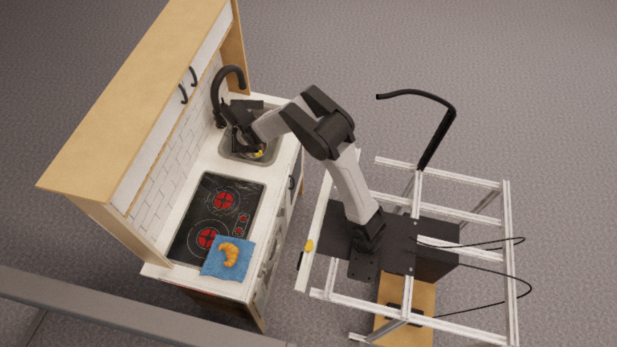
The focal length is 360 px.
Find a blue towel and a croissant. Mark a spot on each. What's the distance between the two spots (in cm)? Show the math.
Blue towel: at (222, 271), depth ≈ 88.6 cm
Croissant: at (234, 252), depth ≈ 89.4 cm
Difference in the image plane ≈ 5.4 cm
Depth difference = 89.4 - 88.6 = 0.8 cm
Total distance = sqrt(difference in the image plane^2 + depth difference^2) = sqrt(5.4^2 + 0.8^2) = 5.5 cm
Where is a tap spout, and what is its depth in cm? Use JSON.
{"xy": [240, 77], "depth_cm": 107.3}
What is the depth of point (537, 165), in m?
1.871
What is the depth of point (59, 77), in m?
2.073
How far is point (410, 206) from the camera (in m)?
1.037
